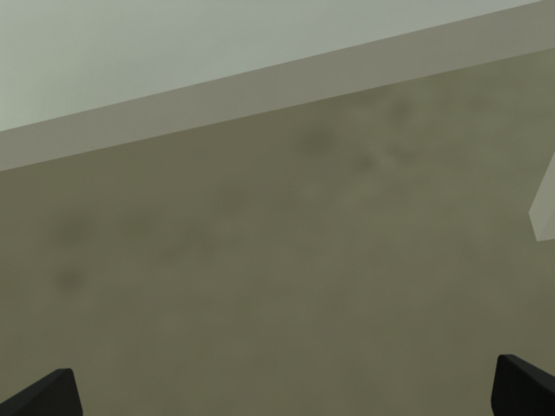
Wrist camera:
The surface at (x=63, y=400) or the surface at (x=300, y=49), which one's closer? the surface at (x=63, y=400)
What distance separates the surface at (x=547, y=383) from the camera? 9.2 centimeters
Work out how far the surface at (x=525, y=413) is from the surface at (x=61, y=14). 27.9 centimeters
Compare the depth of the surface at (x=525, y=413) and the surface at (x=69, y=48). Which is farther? the surface at (x=69, y=48)
